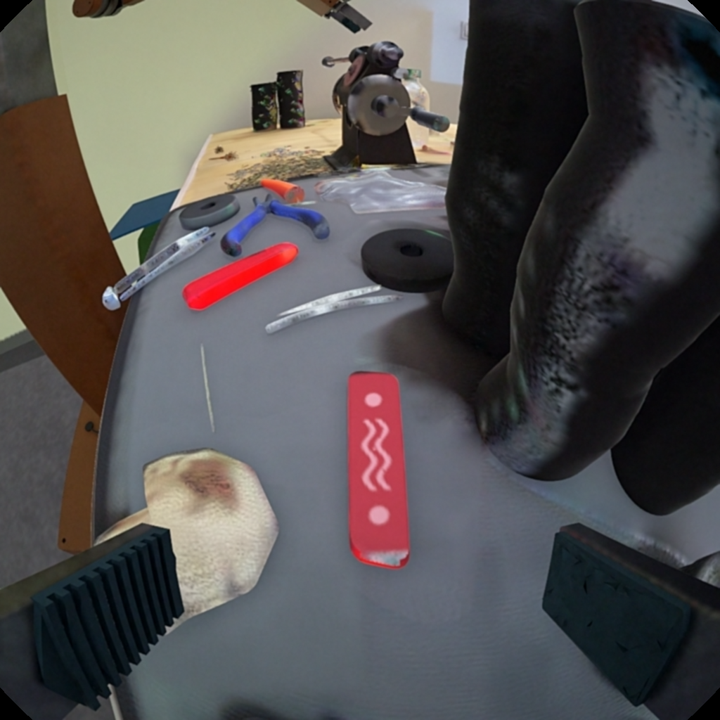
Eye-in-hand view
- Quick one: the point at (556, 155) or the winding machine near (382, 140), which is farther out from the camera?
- The winding machine near (382, 140)
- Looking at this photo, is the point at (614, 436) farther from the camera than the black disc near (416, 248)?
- No
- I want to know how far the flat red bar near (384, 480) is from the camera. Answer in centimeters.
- Roughly 11 centimetres
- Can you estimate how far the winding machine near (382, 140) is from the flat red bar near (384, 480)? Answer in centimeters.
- Roughly 41 centimetres
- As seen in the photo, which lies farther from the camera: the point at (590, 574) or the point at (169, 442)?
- The point at (169, 442)
